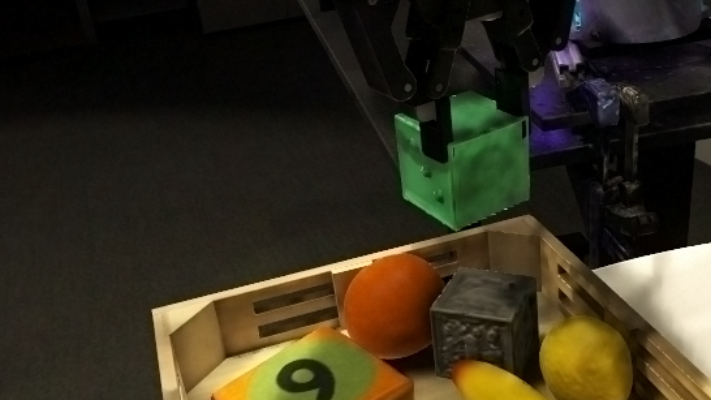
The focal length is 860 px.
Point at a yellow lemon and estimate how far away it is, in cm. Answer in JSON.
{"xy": [569, 349], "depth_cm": 49.6}
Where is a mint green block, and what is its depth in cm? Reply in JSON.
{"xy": [488, 171], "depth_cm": 47.1}
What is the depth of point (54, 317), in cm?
212.4
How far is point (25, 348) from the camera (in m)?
2.008
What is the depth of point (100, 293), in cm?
220.8
